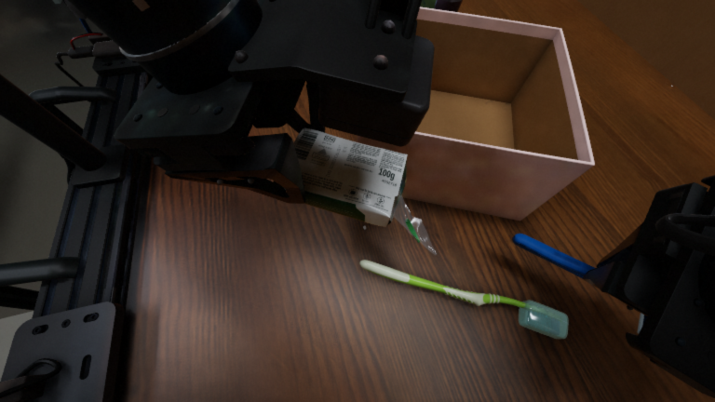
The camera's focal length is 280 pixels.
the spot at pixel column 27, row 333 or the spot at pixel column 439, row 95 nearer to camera The spot at pixel column 27, row 333.
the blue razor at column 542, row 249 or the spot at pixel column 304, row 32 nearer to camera The spot at pixel column 304, row 32.
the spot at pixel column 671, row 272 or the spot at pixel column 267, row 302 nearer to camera The spot at pixel column 671, row 272.
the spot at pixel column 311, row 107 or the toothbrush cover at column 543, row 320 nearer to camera The spot at pixel column 311, row 107.
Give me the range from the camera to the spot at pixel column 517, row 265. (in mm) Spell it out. Two hundred seventy-six millimetres.
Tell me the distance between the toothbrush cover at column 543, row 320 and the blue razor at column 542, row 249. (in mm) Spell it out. Sixty-one millimetres.
